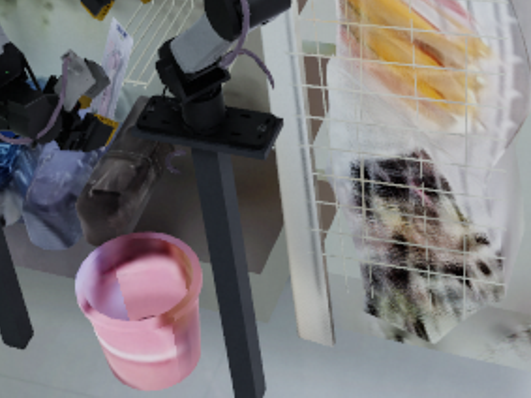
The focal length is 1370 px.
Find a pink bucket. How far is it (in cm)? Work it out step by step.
Position in the image: (122, 278)
Endpoints: (138, 232), (138, 390)
Span in pixels = 390 - 232 = 158 px
True span ~ 27.4 cm
Distance from the camera = focal length * true span / span in pixels = 1370 * 27.4 / 158 = 237.6 cm
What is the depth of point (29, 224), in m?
2.512
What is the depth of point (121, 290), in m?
2.492
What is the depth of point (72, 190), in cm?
250.5
